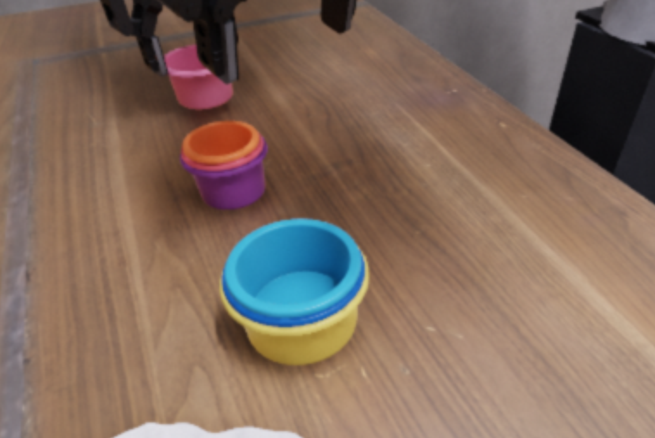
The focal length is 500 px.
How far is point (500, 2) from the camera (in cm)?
109.1
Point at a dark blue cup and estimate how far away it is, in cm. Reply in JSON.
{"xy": [251, 315], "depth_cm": 26.3}
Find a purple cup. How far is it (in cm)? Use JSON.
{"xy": [225, 186], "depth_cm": 38.8}
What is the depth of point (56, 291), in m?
0.350
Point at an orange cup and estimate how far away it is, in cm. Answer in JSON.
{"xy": [209, 141], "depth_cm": 41.1}
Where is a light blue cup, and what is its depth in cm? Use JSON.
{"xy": [270, 265], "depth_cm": 32.0}
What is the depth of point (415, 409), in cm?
27.7
